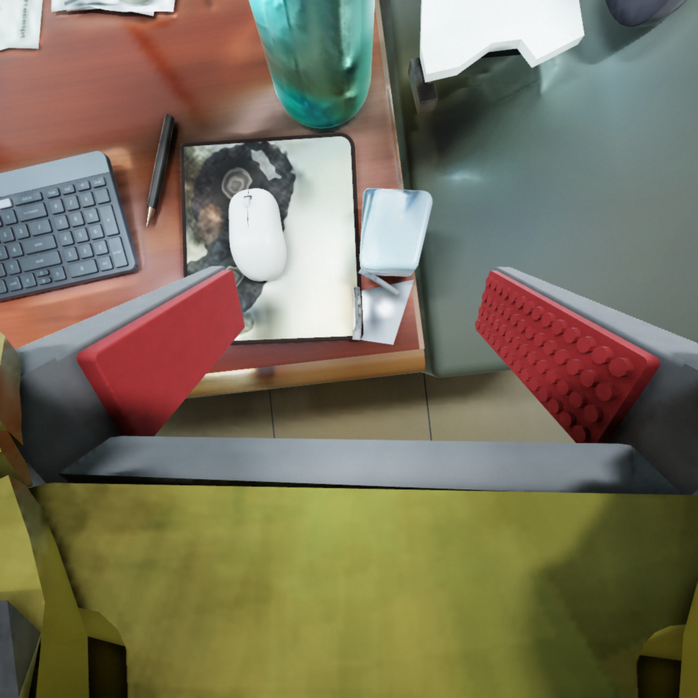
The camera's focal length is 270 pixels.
How much distance separates the camera from the black pen near (168, 120)?
[a] 31.6 centimeters [b] 50.1 centimeters
-> a
What is the direct line distance between the spot at (296, 270) and the white computer mouse near (264, 250)?
[a] 4.4 centimeters [b] 8.1 centimeters
-> a
Let me know the depth of the white card near (380, 306).
[a] 31.5 centimeters [b] 19.6 centimeters
-> a
how far away is the spot at (296, 20) from the camera in this shot
[a] 72.1 centimeters [b] 21.6 centimeters [c] 39.5 centimeters [d] 11.8 centimeters
-> b
